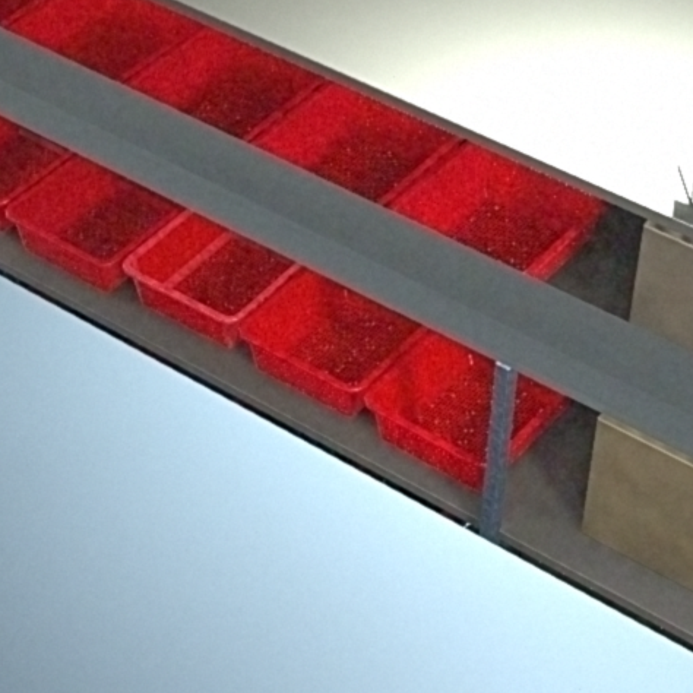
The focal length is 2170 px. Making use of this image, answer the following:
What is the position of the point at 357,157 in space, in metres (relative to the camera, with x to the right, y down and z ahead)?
(0.020, -0.342, 3.921)

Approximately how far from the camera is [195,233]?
14.070ft

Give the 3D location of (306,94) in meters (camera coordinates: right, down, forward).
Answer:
(-0.071, -0.451, 3.877)

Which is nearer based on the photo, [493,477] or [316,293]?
[493,477]

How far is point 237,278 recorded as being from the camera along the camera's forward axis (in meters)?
4.279

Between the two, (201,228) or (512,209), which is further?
(201,228)

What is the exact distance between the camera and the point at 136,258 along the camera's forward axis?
163.66 inches

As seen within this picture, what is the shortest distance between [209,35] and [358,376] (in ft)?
2.285

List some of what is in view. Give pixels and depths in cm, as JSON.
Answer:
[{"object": "grey steel rack", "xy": [490, 506], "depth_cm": 375.6}]

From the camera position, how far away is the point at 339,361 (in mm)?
4111

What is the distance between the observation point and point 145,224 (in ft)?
14.417

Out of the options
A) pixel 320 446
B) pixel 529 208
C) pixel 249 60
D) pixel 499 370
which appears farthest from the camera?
pixel 320 446

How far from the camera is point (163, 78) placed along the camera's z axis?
3.955 m

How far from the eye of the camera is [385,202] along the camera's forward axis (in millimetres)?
3655

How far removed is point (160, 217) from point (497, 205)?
2.853ft

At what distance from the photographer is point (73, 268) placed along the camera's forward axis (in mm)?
4236

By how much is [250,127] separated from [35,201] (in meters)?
0.562

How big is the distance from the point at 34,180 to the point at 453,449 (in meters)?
1.091
